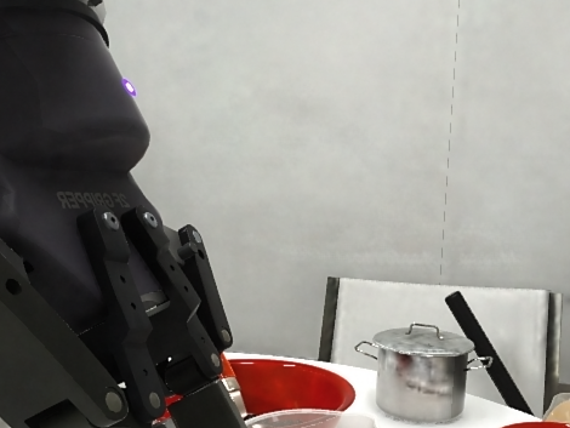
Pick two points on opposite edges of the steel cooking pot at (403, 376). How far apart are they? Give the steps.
Actual size ≈ 6.3 cm
Edge pixels: (417, 421), (423, 355)
Size in pixels = √((423 − 417)² + (421 − 355)²) = 66 px
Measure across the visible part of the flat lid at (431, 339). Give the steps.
Actual size ≈ 9.8 cm
Edge pixels: (376, 333), (474, 345)
Size in pixels = √((474 − 376)² + (345 − 333)²) = 99 px
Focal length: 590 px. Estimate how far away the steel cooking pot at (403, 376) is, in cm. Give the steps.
Depth = focal length × actual size / size in pixels = 590 × 6.3 / 66 = 56.3 cm
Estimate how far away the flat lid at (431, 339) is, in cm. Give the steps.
Depth = focal length × actual size / size in pixels = 590 × 9.8 / 99 = 58.4 cm
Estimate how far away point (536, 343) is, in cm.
110.9
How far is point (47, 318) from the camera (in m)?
0.154
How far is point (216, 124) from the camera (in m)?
1.271
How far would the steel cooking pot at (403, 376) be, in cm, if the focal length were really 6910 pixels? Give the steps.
Depth = focal length × actual size / size in pixels = 6910 × 6.3 / 66 = 659.6 cm
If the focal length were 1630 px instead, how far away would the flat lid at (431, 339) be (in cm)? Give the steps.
Depth = focal length × actual size / size in pixels = 1630 × 9.8 / 99 = 161.4 cm
